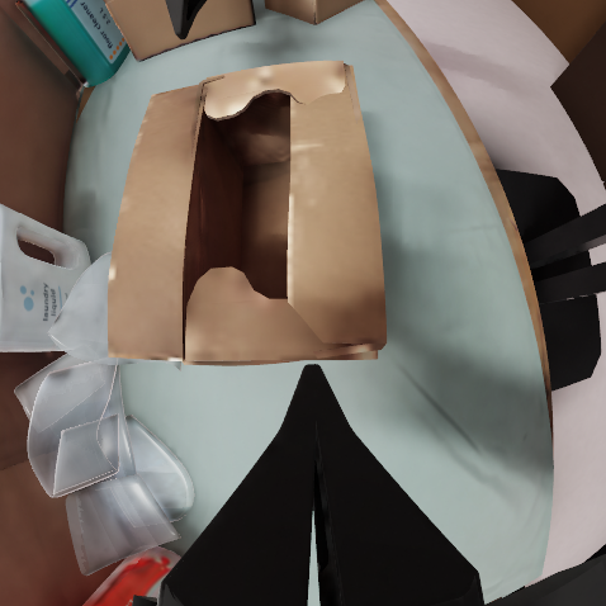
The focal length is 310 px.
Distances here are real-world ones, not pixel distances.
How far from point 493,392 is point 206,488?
0.34 metres

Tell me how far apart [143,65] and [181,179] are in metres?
0.42

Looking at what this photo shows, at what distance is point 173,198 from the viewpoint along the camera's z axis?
172 millimetres

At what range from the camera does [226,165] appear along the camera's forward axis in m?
0.25

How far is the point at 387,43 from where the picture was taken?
352 mm

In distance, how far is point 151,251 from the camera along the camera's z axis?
166 mm

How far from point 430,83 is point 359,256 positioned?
0.38m

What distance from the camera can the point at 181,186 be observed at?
0.17 meters

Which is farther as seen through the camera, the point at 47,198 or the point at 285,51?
the point at 285,51

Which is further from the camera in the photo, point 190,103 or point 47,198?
point 47,198

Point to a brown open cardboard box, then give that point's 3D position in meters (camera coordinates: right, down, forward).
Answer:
(216, 181), at (-0.070, -0.097, 0.227)

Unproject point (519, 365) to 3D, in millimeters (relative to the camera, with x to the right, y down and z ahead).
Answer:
(255, 74, 294)

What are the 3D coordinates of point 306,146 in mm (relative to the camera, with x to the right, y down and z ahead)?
(2, -99, 177)

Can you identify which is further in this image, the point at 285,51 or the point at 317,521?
the point at 285,51

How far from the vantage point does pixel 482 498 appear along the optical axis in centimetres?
27.6

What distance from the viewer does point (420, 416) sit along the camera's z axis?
0.29 metres

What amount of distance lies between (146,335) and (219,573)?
0.15m

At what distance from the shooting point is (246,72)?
182 mm
